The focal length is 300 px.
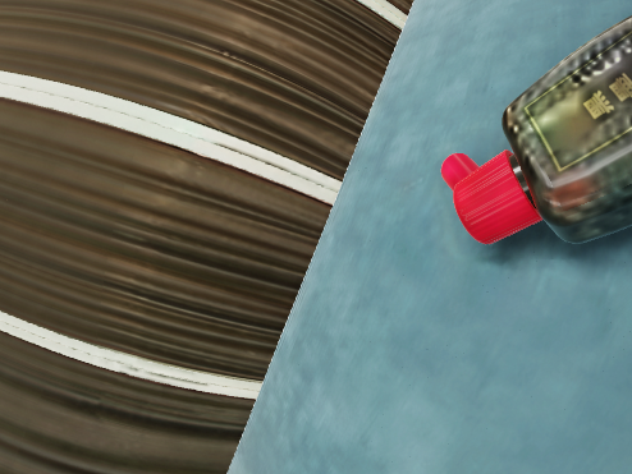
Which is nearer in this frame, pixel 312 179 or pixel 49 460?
pixel 49 460

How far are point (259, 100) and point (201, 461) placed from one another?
0.685 meters

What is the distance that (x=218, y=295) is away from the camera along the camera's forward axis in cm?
58.1

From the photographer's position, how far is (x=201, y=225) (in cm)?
54.2

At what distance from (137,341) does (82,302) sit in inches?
5.79

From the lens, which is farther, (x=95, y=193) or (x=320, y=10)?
(x=320, y=10)

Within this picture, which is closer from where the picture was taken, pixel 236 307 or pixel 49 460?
pixel 49 460

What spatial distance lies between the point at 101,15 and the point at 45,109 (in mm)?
215

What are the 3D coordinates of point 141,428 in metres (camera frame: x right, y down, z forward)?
(-0.321, 0.344, 0.399)

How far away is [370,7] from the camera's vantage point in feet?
1.852

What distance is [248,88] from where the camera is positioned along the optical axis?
0.525 m

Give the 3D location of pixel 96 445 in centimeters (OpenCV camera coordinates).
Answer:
(-36.6, 33.6, 31.1)

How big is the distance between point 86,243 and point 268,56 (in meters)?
0.512

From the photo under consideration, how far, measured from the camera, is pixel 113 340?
510mm

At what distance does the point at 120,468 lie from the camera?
297 mm

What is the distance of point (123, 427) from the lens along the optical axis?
378mm

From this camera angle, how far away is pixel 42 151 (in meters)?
0.386

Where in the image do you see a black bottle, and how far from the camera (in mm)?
(601,107), 46 mm
